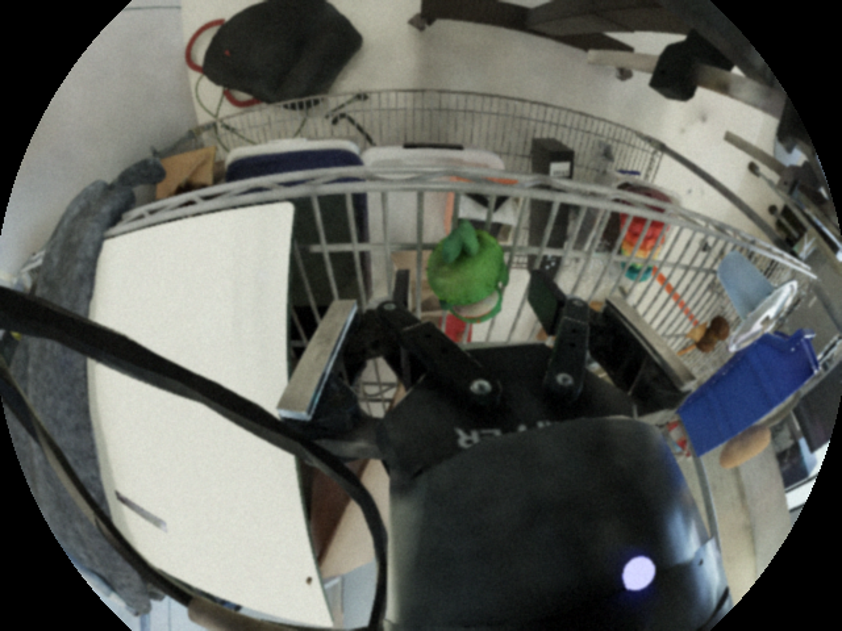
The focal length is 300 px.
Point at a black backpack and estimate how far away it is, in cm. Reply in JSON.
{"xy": [283, 40], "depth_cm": 41.3}
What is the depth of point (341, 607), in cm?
64.9
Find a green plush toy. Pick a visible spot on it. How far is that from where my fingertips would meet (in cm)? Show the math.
Where the fingertips would meet: pixel (469, 277), depth ≈ 17.1 cm
Green plush toy: pixel (478, 267), depth ≈ 15.4 cm
Ahead = object depth − fingertip depth = 15.4 − 17.1 = -1.7 cm
Right of the fingertips ≈ 0.2 cm
Down from the fingertips ≈ -0.3 cm
Straight-line distance = √(ahead² + right² + down²) = √((-1.7)² + 0.2² + (-0.3)²) = 1.7 cm
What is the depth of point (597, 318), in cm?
12.0
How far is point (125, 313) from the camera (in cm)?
13.4
